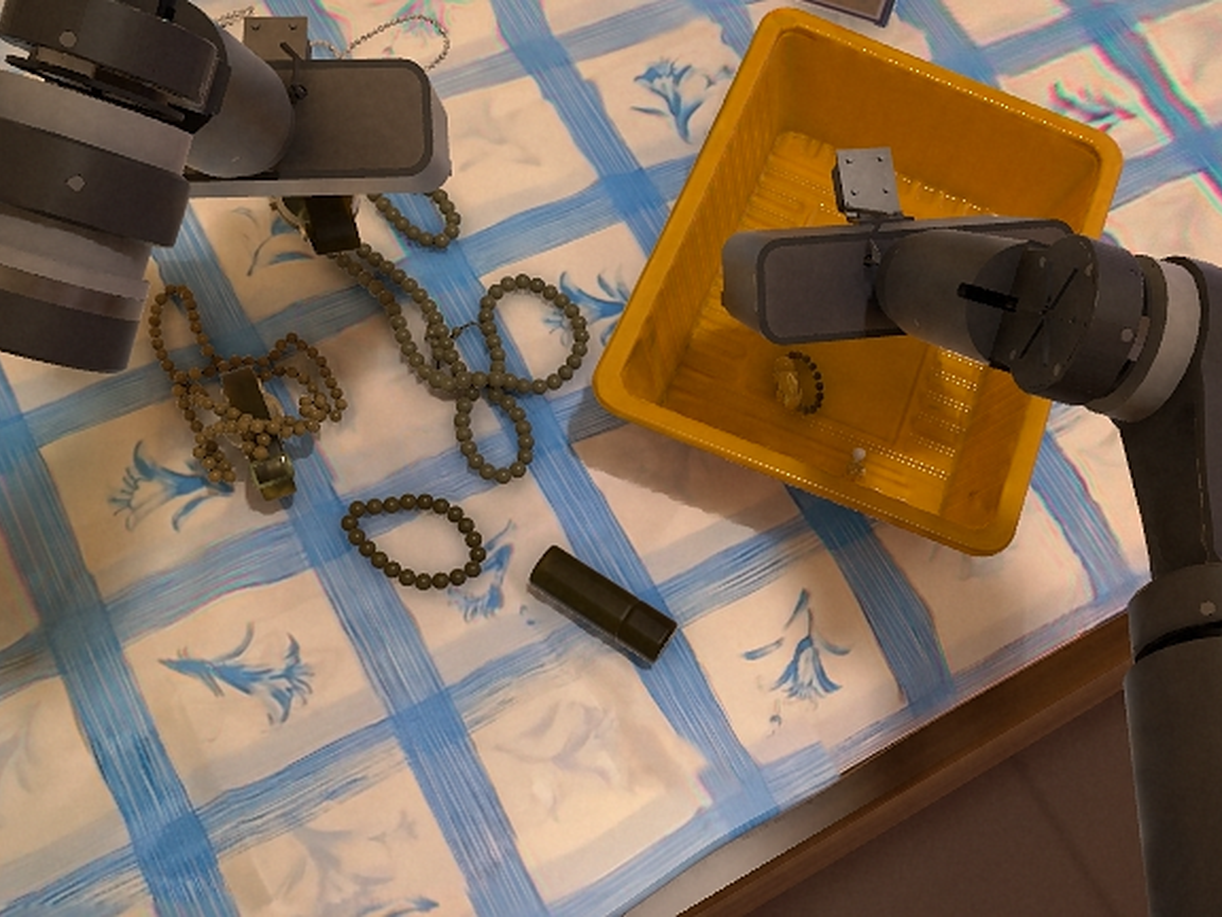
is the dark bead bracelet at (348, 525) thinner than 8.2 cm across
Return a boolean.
true
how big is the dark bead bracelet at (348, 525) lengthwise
6.4 cm end to end.
